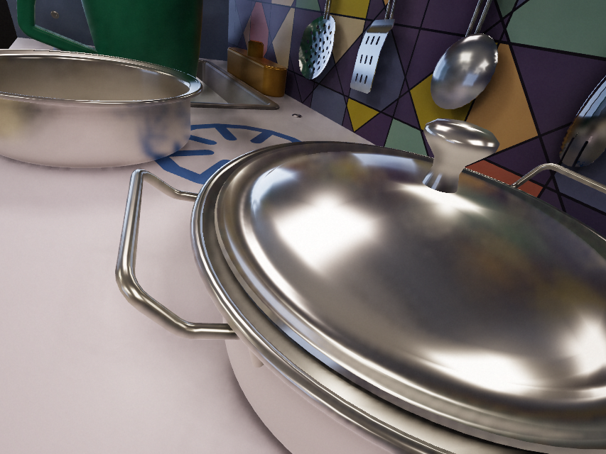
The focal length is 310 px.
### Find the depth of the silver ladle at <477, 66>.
14.4 cm.

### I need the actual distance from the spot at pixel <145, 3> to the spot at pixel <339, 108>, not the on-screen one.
15.8 cm.

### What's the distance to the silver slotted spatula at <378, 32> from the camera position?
19.1 cm.

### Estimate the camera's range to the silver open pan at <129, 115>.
12.7 cm.

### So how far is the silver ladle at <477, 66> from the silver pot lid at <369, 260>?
14.5 cm.

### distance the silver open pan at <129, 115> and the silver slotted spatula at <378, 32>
15.2 cm.

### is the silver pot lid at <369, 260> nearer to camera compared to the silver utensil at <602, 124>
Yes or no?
Yes.

